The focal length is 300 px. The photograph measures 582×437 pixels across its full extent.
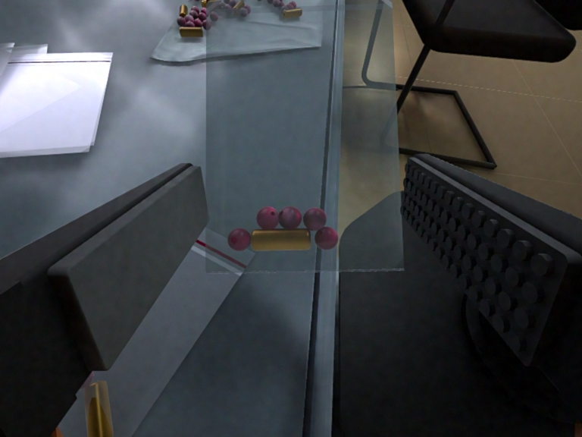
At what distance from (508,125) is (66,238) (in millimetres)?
1681

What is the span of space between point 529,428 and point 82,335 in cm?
47.1

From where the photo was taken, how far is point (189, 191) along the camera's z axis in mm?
88

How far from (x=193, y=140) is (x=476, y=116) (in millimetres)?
1522

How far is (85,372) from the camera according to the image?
48 millimetres

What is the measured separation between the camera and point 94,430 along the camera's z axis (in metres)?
0.10

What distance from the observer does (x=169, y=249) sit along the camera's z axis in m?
0.07

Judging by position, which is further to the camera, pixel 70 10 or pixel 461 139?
pixel 461 139

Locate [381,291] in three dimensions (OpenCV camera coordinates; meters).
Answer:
(0.126, 0.102, 0.414)

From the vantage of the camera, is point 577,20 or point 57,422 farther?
point 577,20

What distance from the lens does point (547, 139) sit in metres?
1.30

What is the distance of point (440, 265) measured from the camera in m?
0.45

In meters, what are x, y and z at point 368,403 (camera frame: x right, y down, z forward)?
(0.088, 0.209, 0.337)

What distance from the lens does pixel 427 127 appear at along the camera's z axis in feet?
4.19

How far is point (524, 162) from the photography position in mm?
1196

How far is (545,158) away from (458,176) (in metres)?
1.54

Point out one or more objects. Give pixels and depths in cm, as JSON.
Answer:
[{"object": "clear zip bag", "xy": [308, 143], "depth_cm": 9.2}, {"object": "empty zip bag", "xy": [45, 105], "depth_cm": 19.2}]
